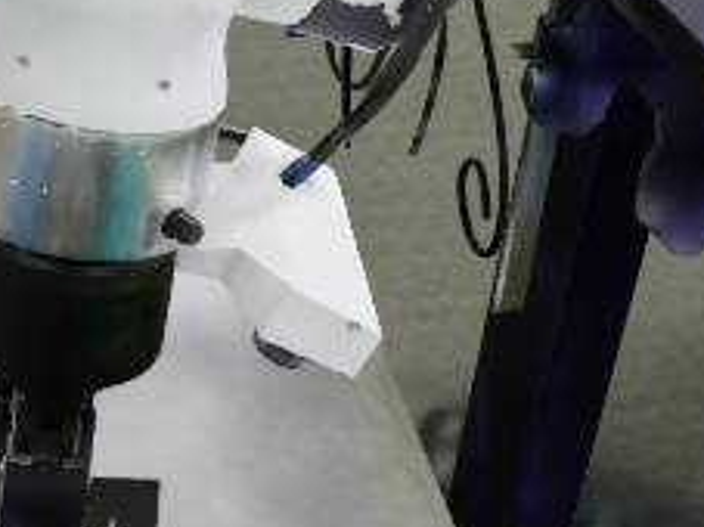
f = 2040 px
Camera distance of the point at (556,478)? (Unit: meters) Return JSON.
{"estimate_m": 1.31}
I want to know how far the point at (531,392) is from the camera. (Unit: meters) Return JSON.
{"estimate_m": 1.26}
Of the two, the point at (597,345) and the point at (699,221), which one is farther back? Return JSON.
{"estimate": "point at (597,345)"}
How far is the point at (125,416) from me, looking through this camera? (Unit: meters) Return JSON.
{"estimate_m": 1.07}
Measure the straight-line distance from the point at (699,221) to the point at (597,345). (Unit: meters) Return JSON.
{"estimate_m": 0.22}
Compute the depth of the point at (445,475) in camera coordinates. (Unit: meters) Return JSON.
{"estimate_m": 1.72}
